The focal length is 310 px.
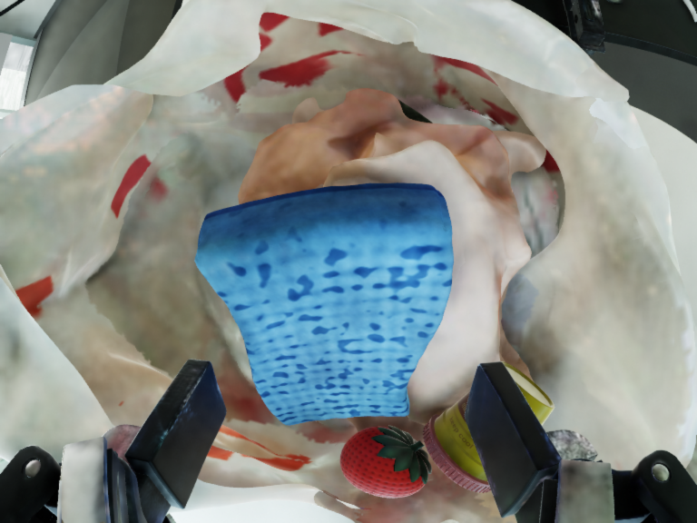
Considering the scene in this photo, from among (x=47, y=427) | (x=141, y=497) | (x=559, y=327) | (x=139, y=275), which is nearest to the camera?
(x=141, y=497)

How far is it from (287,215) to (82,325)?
178mm

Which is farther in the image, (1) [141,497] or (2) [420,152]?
(2) [420,152]

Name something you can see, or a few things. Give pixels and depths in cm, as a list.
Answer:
- toy strawberry (399, 464): 12.3 cm

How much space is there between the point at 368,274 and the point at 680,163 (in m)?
0.250

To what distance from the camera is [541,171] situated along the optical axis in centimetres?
16.8

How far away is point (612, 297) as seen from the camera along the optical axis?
7.2cm

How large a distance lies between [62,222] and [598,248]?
214 mm

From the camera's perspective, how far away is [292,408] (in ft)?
0.420

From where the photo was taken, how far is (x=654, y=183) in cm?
6.5

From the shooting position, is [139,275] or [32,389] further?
[139,275]

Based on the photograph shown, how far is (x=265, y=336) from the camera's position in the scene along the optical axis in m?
0.093

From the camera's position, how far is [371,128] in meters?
0.154

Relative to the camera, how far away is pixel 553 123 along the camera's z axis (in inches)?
3.28

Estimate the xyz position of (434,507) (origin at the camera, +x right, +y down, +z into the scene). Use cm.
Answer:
(4.9, 14.1, 13.7)

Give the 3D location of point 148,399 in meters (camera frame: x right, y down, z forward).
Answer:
(-0.110, 0.075, 0.137)

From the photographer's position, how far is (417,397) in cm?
13.6

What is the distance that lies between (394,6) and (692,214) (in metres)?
0.247
